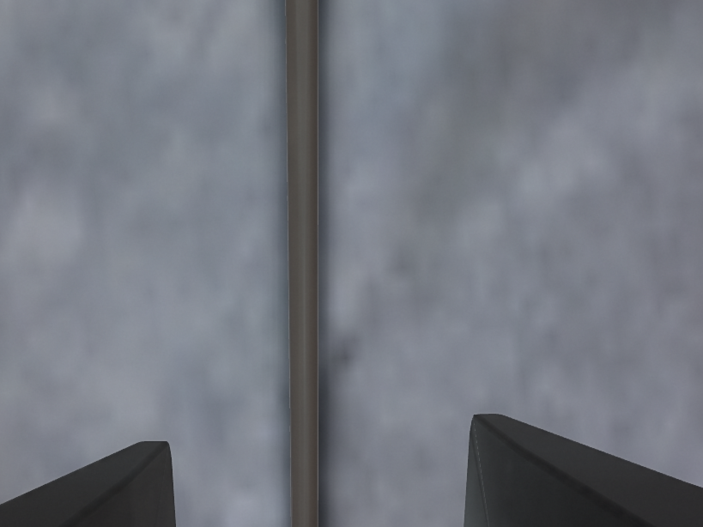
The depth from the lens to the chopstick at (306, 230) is 5.7 in.
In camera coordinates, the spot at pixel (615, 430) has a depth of 6.1 in.
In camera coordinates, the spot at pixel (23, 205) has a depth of 5.8 in.
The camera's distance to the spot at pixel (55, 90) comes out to 5.8 in.
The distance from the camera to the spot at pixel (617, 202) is 6.0 in.
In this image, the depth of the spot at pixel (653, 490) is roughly 1.9 in.
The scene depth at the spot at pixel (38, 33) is 5.8 in.
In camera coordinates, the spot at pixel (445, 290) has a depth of 6.0 in.
